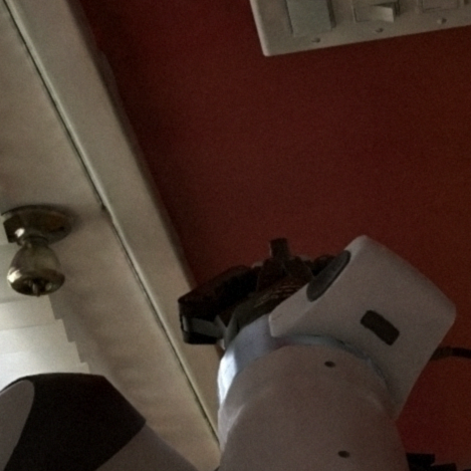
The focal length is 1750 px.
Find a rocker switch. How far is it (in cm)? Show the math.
Pixel: (309, 20)
Endpoints: (289, 11), (327, 3)
Size in pixels = √((327 − 289)² + (11 − 3)²) = 39 px
Real size ≈ 2.7 cm
Distance = focal length × real size / size in pixels = 1750 × 2.7 / 39 = 121.2 cm
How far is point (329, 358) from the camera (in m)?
0.84
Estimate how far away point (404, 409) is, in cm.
195.5
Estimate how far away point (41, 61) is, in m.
1.23
